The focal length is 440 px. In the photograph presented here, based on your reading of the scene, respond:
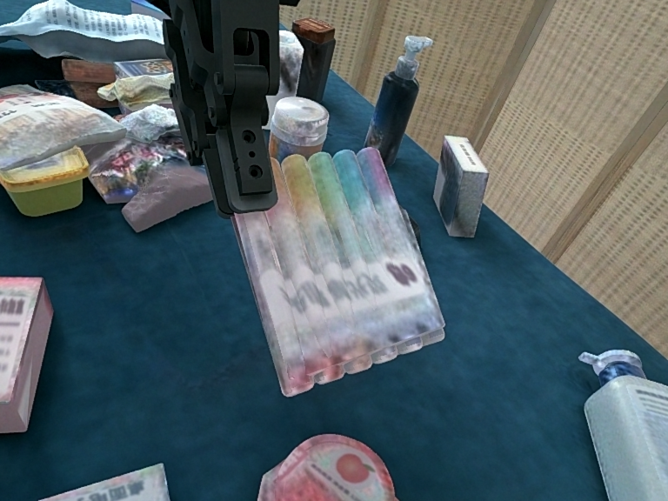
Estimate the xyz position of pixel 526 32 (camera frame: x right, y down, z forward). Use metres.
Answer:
(0.589, -0.666, 1.343)

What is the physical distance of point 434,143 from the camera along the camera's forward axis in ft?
5.382

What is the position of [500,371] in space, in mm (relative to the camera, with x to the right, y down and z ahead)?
(157, 115, 415)

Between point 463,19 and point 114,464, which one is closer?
point 114,464

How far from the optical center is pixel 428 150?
166.4 cm

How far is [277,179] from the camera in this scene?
8.46 inches

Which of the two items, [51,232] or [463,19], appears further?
[463,19]

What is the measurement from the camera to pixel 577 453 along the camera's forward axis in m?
0.369

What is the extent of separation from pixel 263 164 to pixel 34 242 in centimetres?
32.5

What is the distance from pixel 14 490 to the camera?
26.5 cm

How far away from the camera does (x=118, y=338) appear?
0.354 metres

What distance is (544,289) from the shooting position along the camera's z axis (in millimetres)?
521

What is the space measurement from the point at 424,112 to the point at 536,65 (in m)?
0.385

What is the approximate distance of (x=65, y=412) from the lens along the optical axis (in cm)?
30.4

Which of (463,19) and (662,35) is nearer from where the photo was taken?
(662,35)

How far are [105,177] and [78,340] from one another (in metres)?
0.191

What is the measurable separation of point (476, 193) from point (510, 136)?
105.8cm

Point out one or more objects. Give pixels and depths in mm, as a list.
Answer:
- yellow container (34, 180): 394 mm
- box (460, 218): 543 mm
